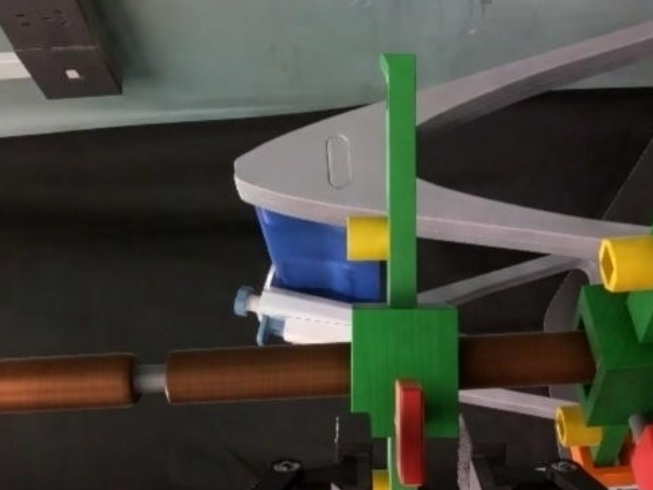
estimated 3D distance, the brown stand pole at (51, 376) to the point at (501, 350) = 0.130 m
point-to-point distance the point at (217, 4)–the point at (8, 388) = 0.654 m
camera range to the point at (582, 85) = 0.964 m
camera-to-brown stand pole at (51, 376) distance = 0.225 m
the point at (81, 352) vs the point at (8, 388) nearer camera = the point at (8, 388)
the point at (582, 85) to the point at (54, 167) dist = 0.675 m
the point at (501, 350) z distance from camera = 0.221 m
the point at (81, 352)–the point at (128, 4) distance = 0.390 m
